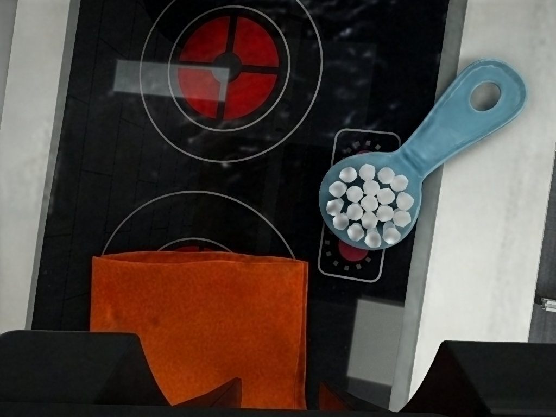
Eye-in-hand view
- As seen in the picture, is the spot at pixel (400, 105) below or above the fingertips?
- Above
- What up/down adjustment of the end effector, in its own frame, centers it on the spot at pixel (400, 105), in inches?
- Up 4.2 in
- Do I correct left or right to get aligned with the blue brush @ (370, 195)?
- Right
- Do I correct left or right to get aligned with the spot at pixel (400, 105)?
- Right
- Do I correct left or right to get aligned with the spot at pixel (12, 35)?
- Left
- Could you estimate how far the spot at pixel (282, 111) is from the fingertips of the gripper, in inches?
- About 4.8 in
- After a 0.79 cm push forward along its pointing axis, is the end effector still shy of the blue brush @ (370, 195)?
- Yes
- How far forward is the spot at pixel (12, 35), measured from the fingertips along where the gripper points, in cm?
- About 11.0 cm
